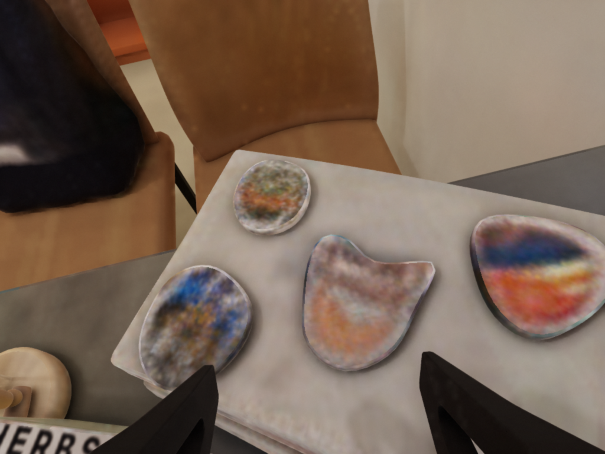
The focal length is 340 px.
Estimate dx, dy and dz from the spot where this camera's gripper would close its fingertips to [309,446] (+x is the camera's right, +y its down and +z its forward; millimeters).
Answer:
(-2, 49, 41)

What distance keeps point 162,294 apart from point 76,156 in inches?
23.68

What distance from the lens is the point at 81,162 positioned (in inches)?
25.63

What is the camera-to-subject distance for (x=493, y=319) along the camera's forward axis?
16.1cm

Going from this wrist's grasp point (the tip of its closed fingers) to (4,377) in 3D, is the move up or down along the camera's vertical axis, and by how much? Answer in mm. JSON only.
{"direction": "down", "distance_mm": 56}

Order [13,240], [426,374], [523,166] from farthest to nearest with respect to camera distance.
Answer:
1. [13,240]
2. [523,166]
3. [426,374]

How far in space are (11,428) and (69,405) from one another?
0.080 metres

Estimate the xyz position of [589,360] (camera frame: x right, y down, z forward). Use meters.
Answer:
(0.125, 0.058, 0.148)

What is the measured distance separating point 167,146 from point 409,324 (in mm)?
805

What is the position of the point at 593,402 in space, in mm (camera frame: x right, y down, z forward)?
(120, 72, 140)

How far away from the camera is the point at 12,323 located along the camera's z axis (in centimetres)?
27.5

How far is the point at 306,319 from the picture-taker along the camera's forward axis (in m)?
0.164

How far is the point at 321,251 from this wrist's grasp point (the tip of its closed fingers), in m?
0.084

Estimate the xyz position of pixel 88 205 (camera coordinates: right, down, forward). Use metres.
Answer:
(-0.465, -0.047, 0.734)

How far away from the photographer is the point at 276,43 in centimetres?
66.7

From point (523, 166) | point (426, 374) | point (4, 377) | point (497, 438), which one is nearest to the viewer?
point (497, 438)

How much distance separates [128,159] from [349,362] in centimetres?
71.5

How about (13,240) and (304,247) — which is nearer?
(304,247)

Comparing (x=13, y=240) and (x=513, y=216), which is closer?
(x=513, y=216)

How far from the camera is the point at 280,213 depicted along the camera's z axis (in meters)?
0.198

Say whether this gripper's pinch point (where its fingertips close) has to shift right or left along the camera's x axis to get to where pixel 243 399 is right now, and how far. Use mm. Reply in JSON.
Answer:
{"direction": "left", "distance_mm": 32}

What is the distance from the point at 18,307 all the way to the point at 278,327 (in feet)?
0.826

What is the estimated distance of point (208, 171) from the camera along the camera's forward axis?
74.7cm

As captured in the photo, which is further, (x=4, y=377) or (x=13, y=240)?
(x=13, y=240)

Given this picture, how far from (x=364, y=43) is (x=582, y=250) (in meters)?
0.621

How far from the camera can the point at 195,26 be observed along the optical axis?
594 millimetres

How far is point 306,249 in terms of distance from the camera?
19.1 centimetres
